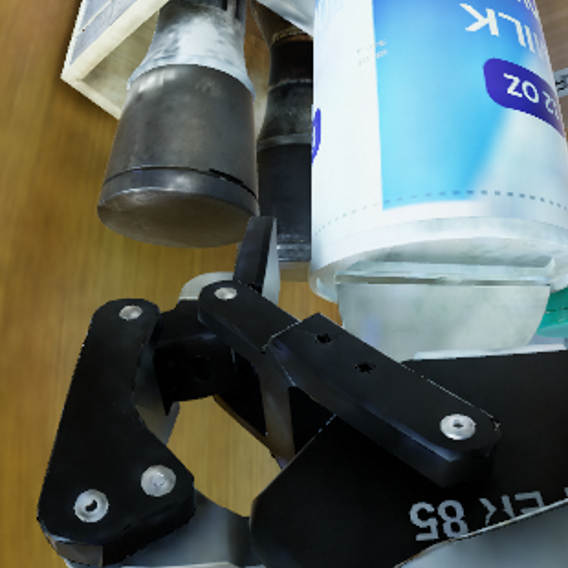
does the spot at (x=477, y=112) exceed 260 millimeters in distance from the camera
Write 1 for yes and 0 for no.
0
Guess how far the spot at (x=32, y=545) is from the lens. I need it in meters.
Approximately 0.202 meters.
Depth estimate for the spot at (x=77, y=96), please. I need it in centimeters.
Looks like 25.0 centimeters.
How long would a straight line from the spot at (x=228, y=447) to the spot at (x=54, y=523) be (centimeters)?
Best guess: 21.4 centimeters.
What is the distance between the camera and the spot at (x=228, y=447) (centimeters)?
That's 27.9 centimeters.
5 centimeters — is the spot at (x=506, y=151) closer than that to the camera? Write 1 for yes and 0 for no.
0
